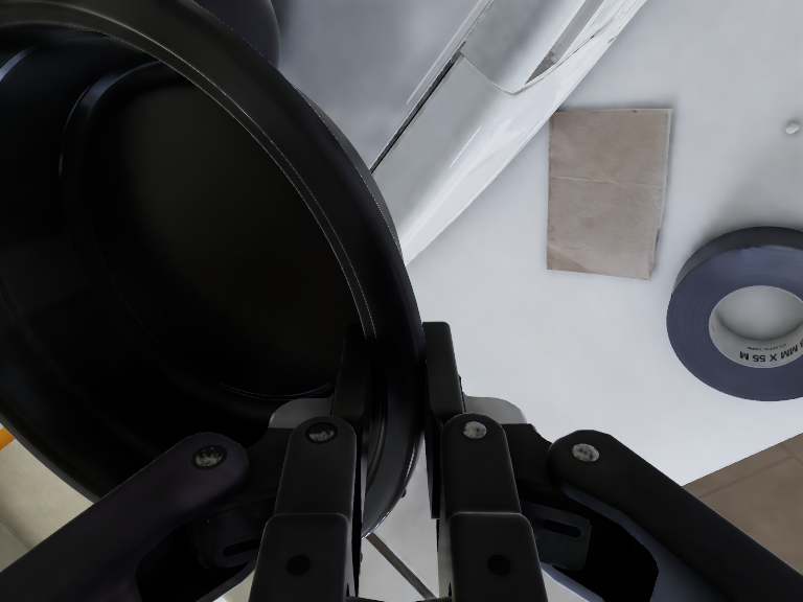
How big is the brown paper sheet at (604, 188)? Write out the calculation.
Actual span ~ 16.5 cm
Edges: (597, 274), (611, 108)
Apparent span = sqrt((611 - 597)**2 + (274 - 108)**2) = 167 px
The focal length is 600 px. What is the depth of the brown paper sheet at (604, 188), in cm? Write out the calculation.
Depth = focal length * actual span / apparent span = 600 * 16.5 / 167 = 59.3 cm
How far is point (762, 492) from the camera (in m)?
1.473
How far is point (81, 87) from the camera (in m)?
0.184
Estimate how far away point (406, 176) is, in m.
0.319
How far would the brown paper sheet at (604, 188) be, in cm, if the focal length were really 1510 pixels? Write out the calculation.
Depth = focal length * actual span / apparent span = 1510 * 16.5 / 167 = 149.2 cm
